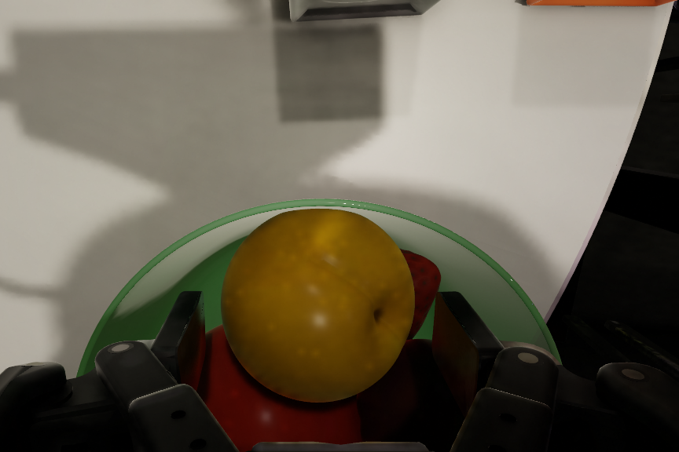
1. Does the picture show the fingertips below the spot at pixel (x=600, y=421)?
no
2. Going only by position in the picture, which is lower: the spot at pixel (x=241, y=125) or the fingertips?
the fingertips
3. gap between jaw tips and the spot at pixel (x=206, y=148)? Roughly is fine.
0.09 meters
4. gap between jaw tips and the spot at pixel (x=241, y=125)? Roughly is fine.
0.09 meters
